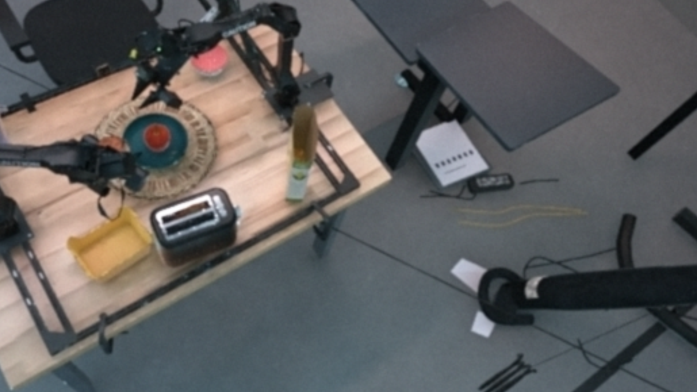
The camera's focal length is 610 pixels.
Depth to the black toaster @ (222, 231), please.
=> 1.63 m
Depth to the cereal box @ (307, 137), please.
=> 1.84 m
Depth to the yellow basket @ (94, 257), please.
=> 1.67 m
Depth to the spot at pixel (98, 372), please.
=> 2.29 m
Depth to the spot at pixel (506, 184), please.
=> 2.96 m
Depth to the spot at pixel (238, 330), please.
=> 2.45 m
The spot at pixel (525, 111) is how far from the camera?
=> 2.19 m
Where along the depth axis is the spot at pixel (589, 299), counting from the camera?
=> 2.46 m
